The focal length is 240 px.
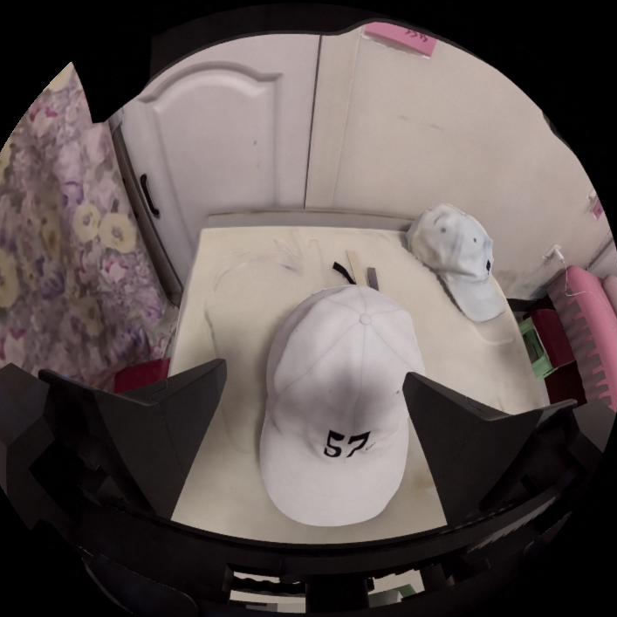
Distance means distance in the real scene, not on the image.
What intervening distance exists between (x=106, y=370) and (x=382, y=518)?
0.61 metres

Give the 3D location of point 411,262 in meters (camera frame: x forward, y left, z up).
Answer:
(0.466, -0.215, 0.098)

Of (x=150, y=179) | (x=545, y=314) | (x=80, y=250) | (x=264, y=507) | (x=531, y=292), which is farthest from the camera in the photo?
(x=531, y=292)

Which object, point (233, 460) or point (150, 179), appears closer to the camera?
point (233, 460)

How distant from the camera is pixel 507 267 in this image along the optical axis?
30.29 inches

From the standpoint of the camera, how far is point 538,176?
1.337 ft

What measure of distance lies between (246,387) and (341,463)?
166 millimetres

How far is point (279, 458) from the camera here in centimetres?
20.6

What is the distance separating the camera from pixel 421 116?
1.165 feet

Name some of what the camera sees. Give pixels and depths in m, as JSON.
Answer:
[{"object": "dark red cushion", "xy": [553, 348], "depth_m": 0.637}, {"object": "white cap", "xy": [346, 362], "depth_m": 0.179}, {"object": "green plastic stool", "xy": [526, 329], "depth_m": 0.796}, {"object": "pale blue cap", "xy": [460, 238], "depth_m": 0.371}]

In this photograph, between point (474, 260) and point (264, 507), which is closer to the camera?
point (264, 507)

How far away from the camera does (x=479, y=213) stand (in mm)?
563

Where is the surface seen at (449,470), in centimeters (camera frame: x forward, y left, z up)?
(6.3, -5.2, -5.9)

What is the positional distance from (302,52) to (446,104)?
0.31m

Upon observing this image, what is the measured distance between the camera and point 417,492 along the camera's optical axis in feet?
0.77

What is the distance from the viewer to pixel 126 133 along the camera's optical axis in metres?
0.32

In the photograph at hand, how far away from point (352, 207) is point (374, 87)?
30.8 cm

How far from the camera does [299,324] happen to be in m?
0.20
